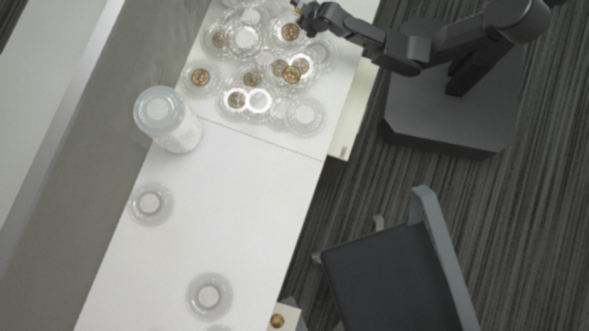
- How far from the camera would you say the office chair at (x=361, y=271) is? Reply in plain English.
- Looks like 1.74 m.
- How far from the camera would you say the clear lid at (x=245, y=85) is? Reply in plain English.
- Looks like 1.53 m.
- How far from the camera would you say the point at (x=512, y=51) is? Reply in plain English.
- Looks like 2.13 m.
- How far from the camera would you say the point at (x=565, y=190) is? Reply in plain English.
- Looks like 2.23 m.
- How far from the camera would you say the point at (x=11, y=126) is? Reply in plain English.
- Looks like 1.55 m.
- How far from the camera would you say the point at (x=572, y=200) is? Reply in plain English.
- Looks like 2.22 m.
